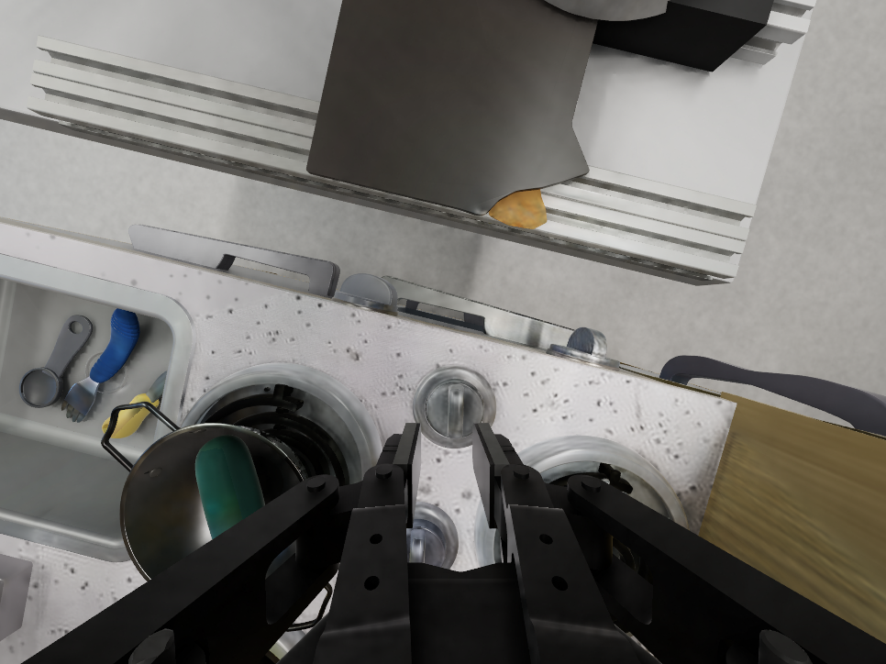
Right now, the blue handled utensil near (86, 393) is 13.4 inches from the gripper tips.
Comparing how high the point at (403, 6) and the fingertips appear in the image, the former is higher.
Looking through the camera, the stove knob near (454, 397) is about 6.5 inches away.
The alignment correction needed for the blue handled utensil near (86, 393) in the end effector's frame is 12.5 inches to the left and 0.5 inches down.
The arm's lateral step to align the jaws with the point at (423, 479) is 0.5 inches to the left.
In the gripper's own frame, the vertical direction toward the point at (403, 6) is up.
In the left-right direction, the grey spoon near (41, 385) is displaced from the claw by 14.3 inches to the left.
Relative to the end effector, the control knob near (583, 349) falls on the right.
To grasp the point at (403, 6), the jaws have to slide left.
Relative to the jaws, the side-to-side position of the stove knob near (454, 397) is 0.2 inches to the right.
